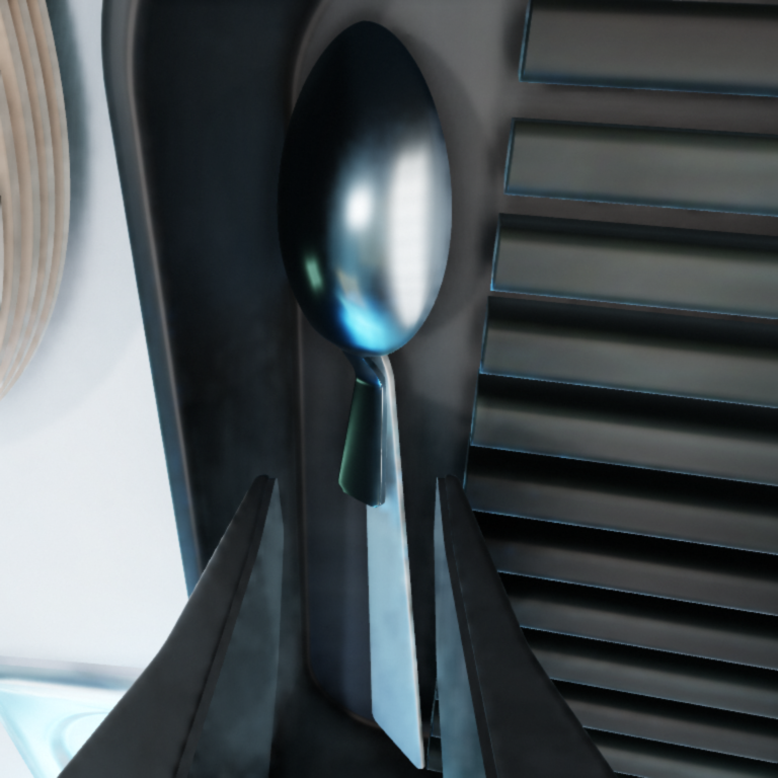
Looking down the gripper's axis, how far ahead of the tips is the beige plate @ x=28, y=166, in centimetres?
3.6
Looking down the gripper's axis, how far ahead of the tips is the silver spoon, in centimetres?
2.3
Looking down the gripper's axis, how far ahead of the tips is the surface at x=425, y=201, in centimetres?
1.8
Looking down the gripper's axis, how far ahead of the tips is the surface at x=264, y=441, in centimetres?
2.2
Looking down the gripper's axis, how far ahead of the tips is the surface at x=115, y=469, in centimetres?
6.2
